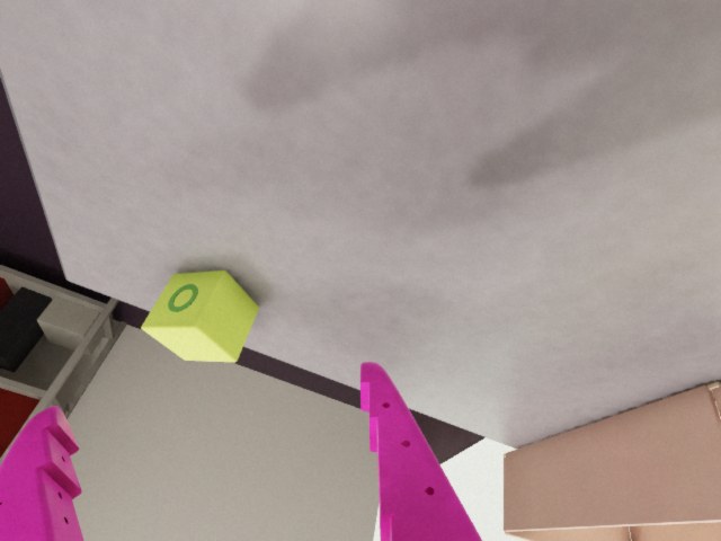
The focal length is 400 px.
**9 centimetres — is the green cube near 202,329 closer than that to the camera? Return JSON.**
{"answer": false}

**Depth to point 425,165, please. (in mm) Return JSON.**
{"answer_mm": 113}

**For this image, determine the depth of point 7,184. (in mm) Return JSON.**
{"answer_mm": 1434}

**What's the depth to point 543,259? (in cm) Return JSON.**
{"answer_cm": 13.3}

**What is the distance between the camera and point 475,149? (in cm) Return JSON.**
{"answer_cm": 10.6}

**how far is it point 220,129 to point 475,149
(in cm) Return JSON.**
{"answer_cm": 7.3}

